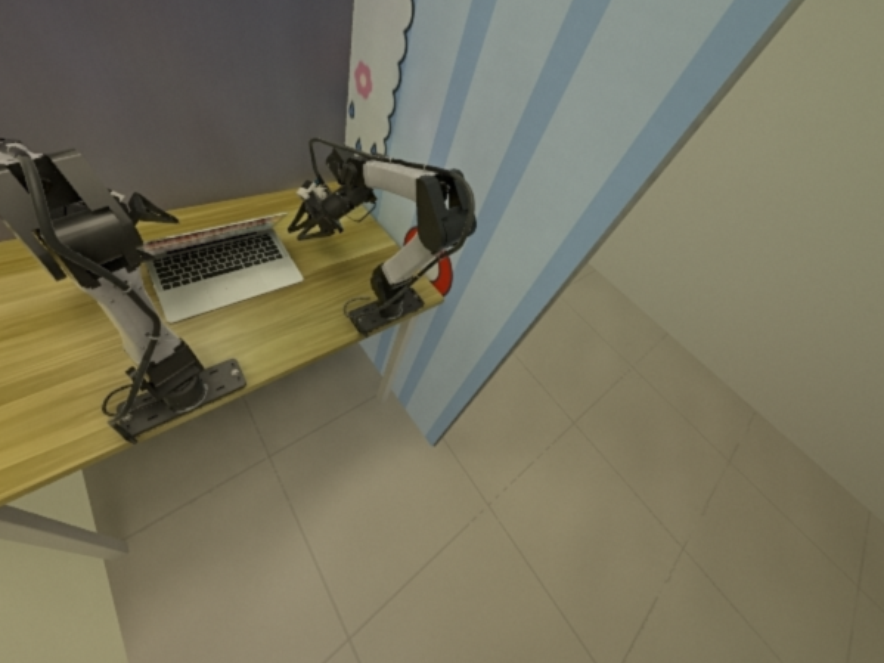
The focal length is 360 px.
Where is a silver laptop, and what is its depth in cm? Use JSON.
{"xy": [229, 262], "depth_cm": 90.1}
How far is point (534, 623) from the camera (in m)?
1.185
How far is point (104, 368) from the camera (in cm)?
68.3
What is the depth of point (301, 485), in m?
1.271
